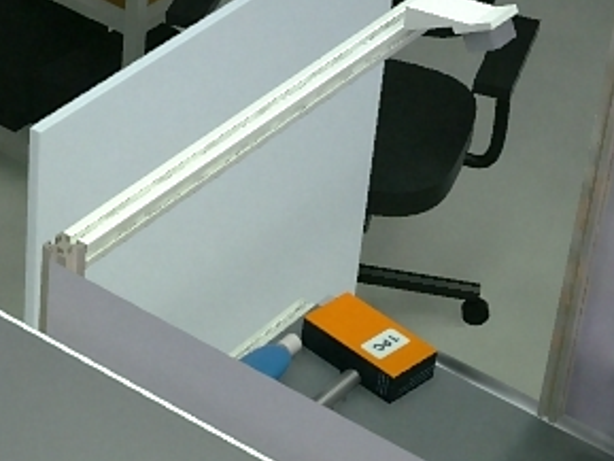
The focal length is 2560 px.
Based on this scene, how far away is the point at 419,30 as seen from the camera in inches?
109.40

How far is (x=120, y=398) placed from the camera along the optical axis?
2211 mm

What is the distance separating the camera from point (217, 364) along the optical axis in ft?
7.463

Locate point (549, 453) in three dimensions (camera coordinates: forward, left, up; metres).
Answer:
(3.651, -0.345, -0.318)

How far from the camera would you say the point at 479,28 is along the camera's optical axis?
2.685 meters

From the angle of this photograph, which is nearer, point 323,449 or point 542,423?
point 323,449

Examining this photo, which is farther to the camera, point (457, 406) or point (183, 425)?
point (457, 406)

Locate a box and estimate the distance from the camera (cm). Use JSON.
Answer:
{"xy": [389, 368], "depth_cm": 368.7}

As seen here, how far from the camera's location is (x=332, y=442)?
7.320 feet

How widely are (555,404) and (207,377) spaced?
1469 mm

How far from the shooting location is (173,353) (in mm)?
2304

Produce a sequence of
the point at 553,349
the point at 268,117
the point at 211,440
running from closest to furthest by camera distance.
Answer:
the point at 211,440, the point at 268,117, the point at 553,349

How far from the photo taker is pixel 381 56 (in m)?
2.726

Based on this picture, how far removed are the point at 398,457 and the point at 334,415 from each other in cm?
6.9

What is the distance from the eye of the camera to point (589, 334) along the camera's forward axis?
3.642 m

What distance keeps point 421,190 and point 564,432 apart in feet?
3.463

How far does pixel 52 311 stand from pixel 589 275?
4.406 feet

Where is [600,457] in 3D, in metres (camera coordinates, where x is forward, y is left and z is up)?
(3.655, -0.418, -0.324)
